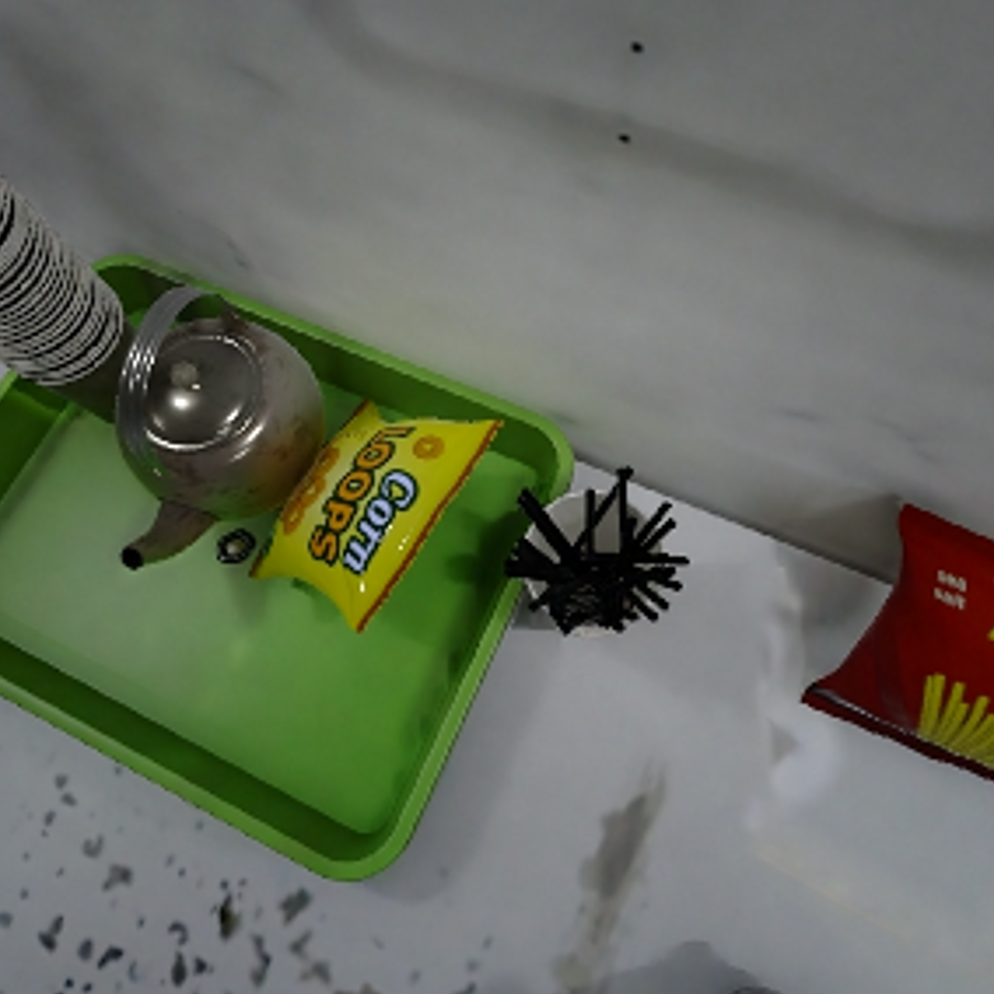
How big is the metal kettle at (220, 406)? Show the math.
True size ≈ 13.1 cm
Edge pixels: (220, 294), (220, 520)
Size in pixels = 520 - 294 = 226 px
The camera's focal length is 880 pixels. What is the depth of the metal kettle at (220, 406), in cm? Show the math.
Distance from the camera = focal length * true size / size in pixels = 880 * 13.1 / 226 = 51.0 cm
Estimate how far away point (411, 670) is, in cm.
51.6
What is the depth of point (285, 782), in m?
0.50
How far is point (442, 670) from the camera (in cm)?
51.5
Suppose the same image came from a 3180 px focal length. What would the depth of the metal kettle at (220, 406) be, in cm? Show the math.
Distance from the camera = focal length * true size / size in pixels = 3180 * 13.1 / 226 = 184.3 cm
